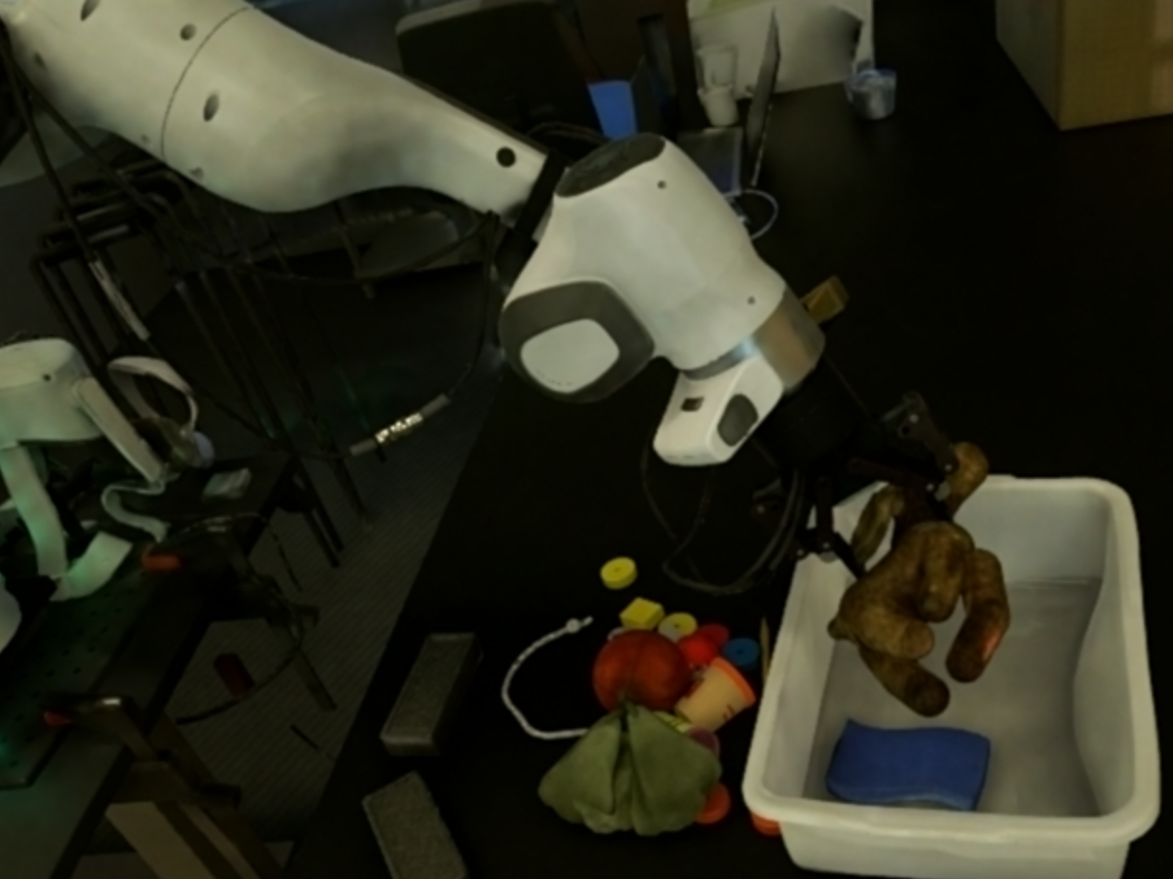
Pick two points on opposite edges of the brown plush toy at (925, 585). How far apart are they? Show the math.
Physical size ~ 11.5 cm
Edge pixels: (863, 659), (969, 534)
Size in the image = sqrt((969 - 863)**2 + (659 - 534)**2) = 164 px
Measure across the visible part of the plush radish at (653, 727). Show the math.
Physical size ~ 15.2 cm
Edge pixels: (606, 832), (684, 660)
Size in the image = sqrt((684 - 606)**2 + (832 - 660)**2) = 189 px
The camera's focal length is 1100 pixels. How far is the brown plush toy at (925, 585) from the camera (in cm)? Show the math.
Depth = focal length * physical size / size in the image = 1100 * 11.5 / 164 = 77.1 cm
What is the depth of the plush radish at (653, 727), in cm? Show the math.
Depth = focal length * physical size / size in the image = 1100 * 15.2 / 189 = 88.5 cm
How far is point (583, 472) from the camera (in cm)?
126.3
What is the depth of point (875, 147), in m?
1.86
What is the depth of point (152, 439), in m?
1.15
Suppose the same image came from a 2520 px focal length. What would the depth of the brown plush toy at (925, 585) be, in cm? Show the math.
Depth = focal length * physical size / size in the image = 2520 * 11.5 / 164 = 176.7 cm
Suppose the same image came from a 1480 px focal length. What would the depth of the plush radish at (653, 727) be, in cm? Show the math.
Depth = focal length * physical size / size in the image = 1480 * 15.2 / 189 = 119.0 cm
